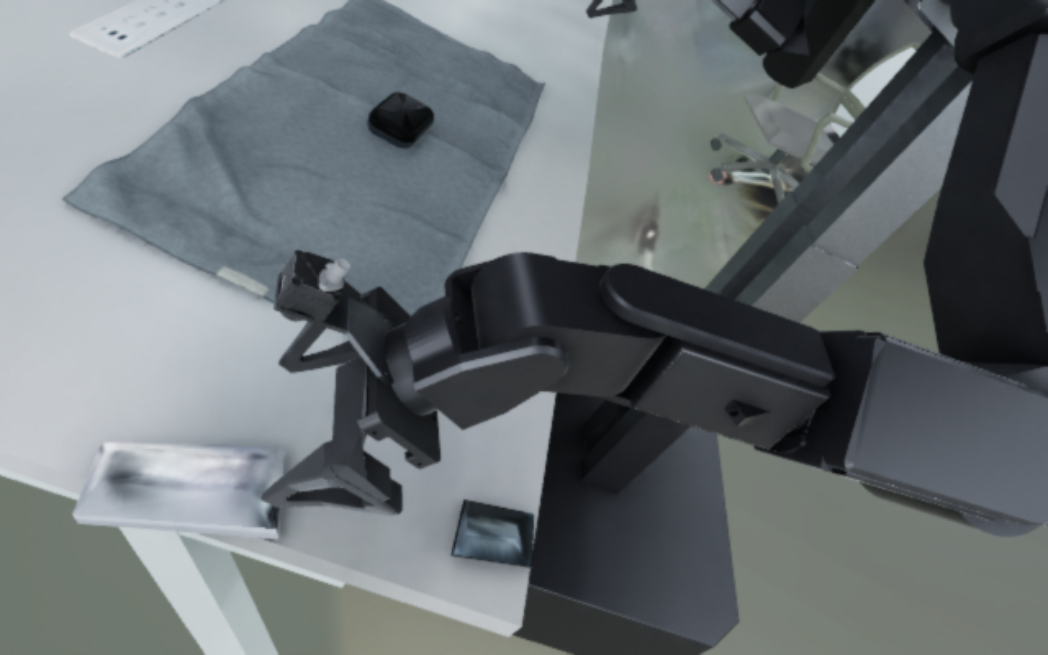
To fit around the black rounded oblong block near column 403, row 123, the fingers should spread 0.068 m.
